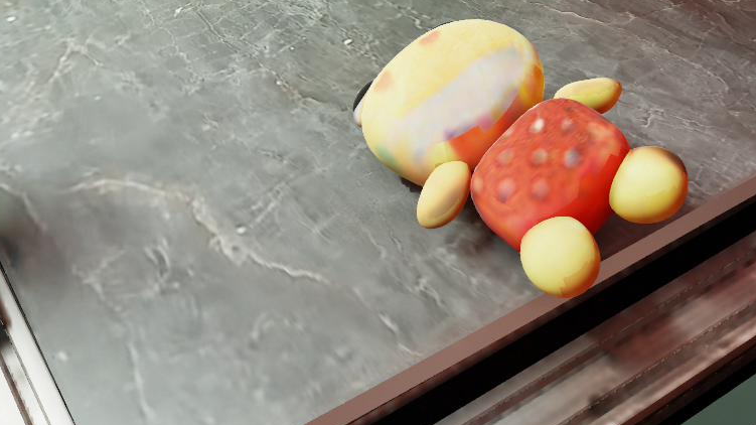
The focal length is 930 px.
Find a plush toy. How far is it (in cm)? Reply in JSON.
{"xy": [561, 168], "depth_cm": 49.0}
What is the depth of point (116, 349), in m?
0.488
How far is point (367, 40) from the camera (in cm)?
67.8
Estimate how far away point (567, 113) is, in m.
0.506
